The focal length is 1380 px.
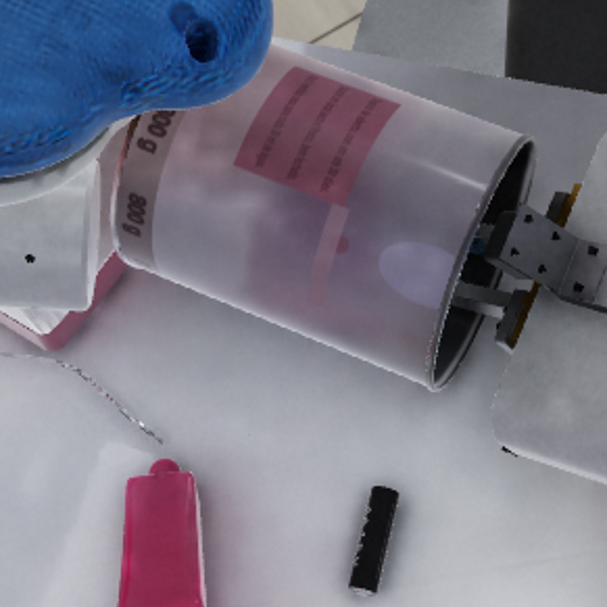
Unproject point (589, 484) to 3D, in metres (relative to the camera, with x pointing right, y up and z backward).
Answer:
(0.138, -0.087, -0.663)

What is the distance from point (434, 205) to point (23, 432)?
0.821 feet

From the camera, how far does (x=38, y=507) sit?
0.688 metres

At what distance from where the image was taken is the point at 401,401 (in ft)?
2.265

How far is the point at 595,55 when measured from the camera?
1010 millimetres

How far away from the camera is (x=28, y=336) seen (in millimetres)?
718

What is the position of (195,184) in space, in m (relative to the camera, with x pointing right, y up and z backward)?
(-0.048, 0.053, -0.621)

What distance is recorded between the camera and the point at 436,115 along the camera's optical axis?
2.046 ft

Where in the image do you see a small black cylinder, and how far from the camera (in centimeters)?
[378,543], 64.9 centimeters

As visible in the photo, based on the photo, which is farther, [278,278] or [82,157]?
[278,278]

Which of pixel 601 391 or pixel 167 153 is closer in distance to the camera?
pixel 601 391

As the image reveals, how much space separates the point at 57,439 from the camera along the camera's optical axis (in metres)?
0.702

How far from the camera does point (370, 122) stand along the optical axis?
0.614 meters

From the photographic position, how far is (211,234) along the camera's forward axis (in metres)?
0.626

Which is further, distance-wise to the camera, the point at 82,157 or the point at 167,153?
the point at 167,153

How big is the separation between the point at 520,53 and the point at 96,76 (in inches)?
33.80

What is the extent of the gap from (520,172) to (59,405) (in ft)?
0.852

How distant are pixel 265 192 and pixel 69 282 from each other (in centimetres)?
12.4
